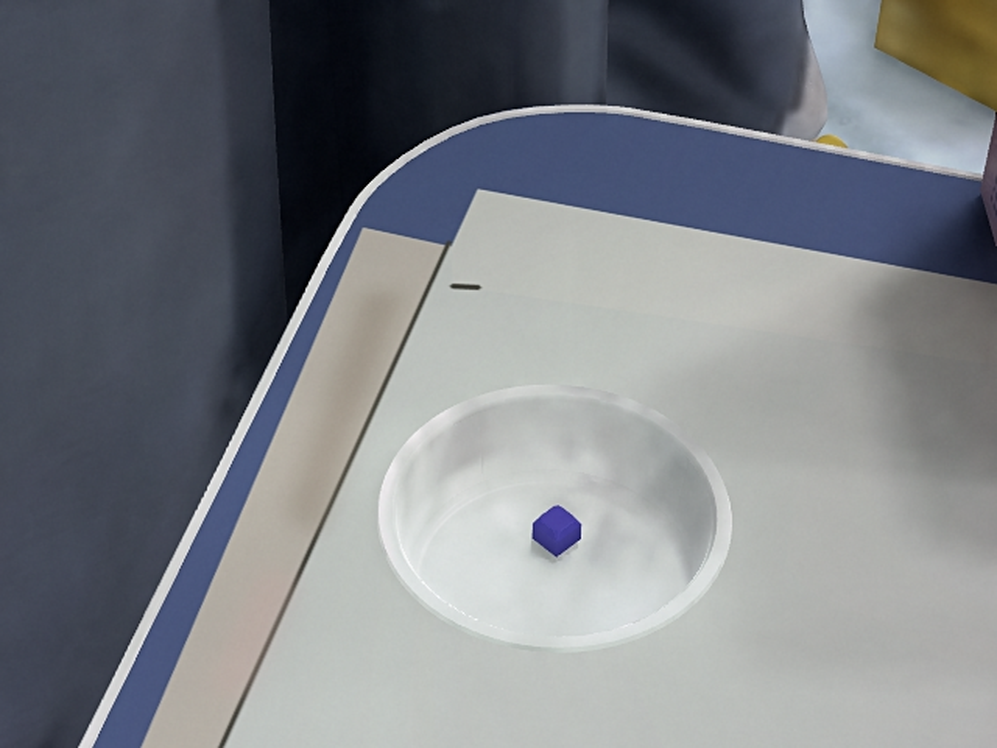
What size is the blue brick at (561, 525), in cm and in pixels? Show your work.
Actual span ≈ 1.0 cm
Edges: (542, 545), (573, 514)
Span in the image = √((573 − 542)² + (545 − 514)²) = 44 px
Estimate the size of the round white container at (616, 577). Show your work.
Actual span ≈ 8.0 cm
Edges: (376, 518), (731, 518)
Span in the image = 731 − 376 = 355 px
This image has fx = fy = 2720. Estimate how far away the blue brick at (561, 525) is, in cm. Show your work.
Depth = focal length × actual span / span in the image = 2720 × 1.0 / 44 = 61.8 cm
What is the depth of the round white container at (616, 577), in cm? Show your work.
Depth = focal length × actual span / span in the image = 2720 × 8.0 / 355 = 61.3 cm
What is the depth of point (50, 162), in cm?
64.5
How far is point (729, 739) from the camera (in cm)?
57.0
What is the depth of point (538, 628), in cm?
61.9
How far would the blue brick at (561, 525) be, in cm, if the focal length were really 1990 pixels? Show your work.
Depth = focal length × actual span / span in the image = 1990 × 1.0 / 44 = 45.2 cm
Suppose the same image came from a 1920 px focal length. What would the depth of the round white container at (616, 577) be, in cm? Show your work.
Depth = focal length × actual span / span in the image = 1920 × 8.0 / 355 = 43.3 cm
